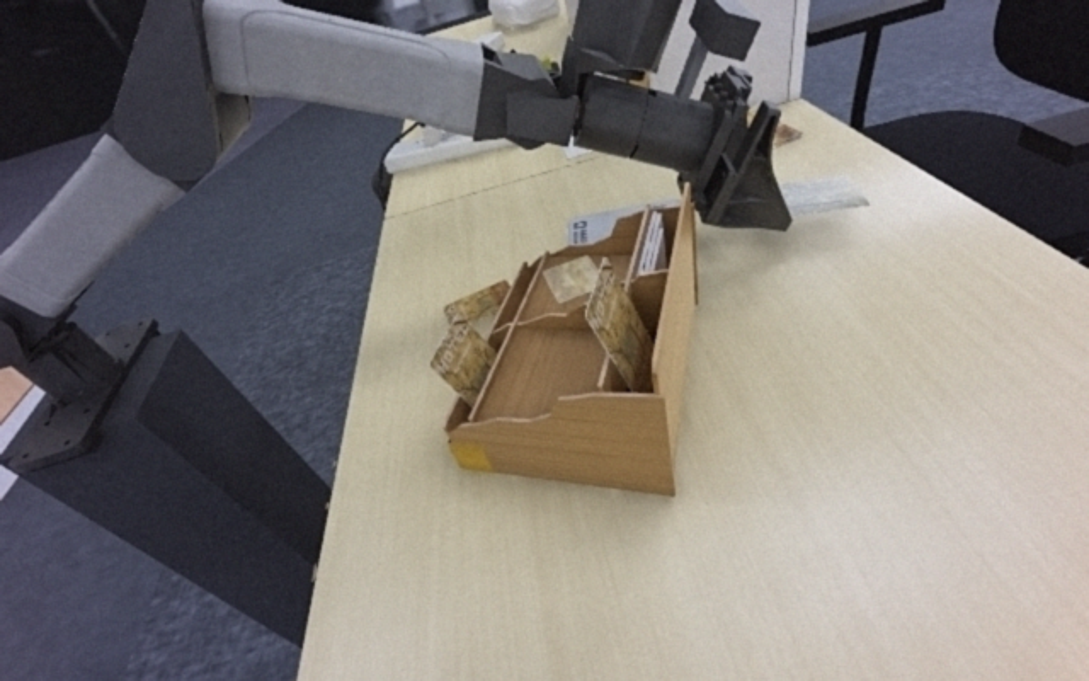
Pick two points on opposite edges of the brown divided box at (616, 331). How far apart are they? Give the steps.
Physical size ≈ 15.7 cm
Opposite edges: (495, 318), (690, 340)
Size in pixels = √((690 - 495)² + (340 - 318)²) = 196 px
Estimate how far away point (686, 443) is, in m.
0.36
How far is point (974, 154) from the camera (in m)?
0.97
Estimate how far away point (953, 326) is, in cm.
38.3
